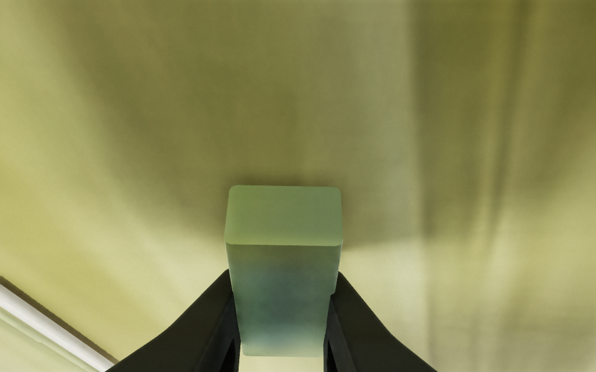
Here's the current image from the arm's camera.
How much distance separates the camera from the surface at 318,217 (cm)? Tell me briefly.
That's 8.8 centimetres.
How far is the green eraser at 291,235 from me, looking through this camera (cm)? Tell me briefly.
Around 8.5 centimetres.
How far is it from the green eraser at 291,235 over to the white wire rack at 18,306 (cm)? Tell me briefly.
They're about 10.1 centimetres apart.
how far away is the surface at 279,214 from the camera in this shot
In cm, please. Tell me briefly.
8.8 centimetres from the camera.
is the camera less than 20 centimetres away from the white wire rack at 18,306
Yes.
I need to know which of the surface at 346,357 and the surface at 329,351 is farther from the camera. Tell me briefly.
Probably the surface at 329,351.
